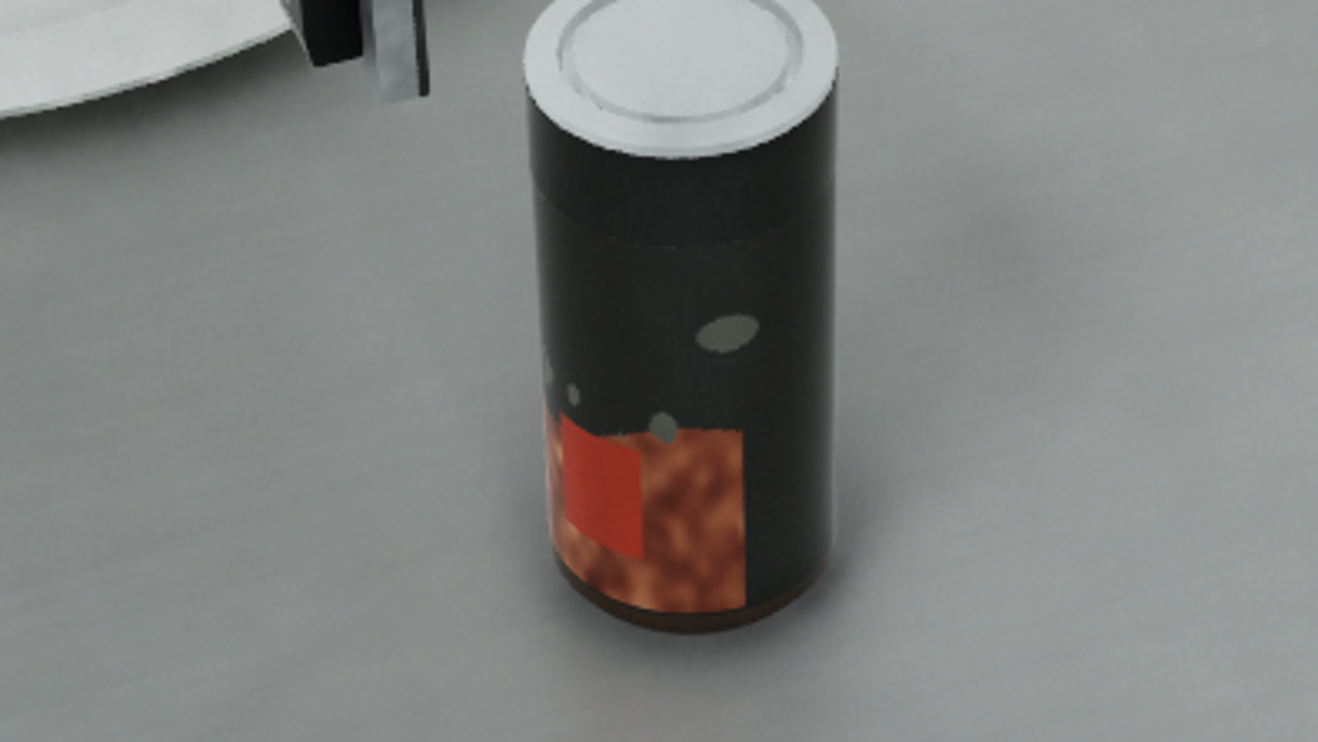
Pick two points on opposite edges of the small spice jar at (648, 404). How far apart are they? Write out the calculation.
Real size ≈ 4.0 cm
Opposite edges: (543, 404), (835, 404)
Size in pixels = 835 − 543 = 292 px
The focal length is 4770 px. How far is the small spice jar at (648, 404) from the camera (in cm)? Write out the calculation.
Depth = focal length × real size ÷ size in pixels = 4770 × 4.0 ÷ 292 = 65.3 cm
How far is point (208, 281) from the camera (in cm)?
73.3
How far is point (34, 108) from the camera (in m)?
0.746
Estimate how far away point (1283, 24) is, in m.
0.773
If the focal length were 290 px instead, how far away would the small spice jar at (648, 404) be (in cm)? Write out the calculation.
Depth = focal length × real size ÷ size in pixels = 290 × 4.0 ÷ 292 = 4.0 cm
